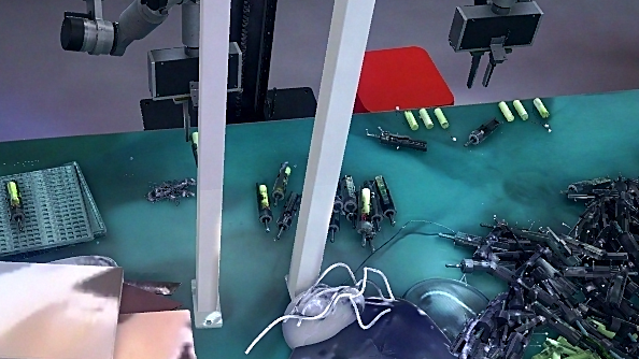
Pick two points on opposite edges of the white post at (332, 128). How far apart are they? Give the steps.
Physical size ≈ 5.3 cm
Edge pixels: (314, 125), (348, 132)
Size in the image = √((348 - 314)² + (132 - 125)²) = 35 px
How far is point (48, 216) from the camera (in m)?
1.722
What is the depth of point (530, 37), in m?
1.809
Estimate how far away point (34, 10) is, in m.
3.454
